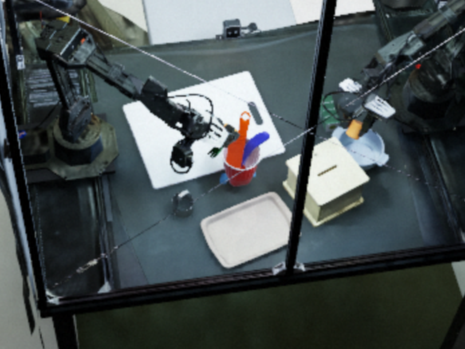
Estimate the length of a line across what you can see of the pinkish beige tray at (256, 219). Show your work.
True size ≈ 14.3 cm
Opposite edges: (239, 204), (260, 254)
Apparent size = √((260 - 239)² + (254 - 204)²) = 54 px
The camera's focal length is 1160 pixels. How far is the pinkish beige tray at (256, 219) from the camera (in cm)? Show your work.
Distance = focal length · true size / apparent size = 1160 · 14.3 / 54 = 307.2 cm
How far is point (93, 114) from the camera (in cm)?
299.0
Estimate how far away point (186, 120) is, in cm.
268.1
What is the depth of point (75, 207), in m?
2.957
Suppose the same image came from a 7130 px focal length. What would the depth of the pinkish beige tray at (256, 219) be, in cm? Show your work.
Distance = focal length · true size / apparent size = 7130 · 14.3 / 54 = 1888.1 cm
